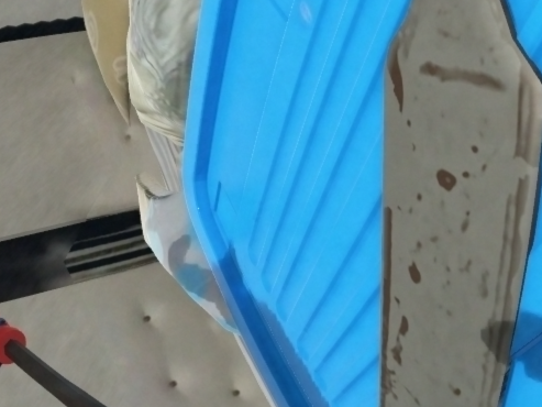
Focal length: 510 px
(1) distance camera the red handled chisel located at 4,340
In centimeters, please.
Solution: 39.3
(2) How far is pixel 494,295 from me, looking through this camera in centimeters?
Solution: 20.7
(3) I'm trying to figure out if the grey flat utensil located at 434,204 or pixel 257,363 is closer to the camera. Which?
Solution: grey flat utensil located at 434,204
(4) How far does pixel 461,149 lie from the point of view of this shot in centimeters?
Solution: 20.2
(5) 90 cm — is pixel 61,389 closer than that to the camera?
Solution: Yes.
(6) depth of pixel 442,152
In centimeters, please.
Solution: 21.2
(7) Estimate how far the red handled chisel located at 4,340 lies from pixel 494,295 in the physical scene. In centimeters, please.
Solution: 38.2
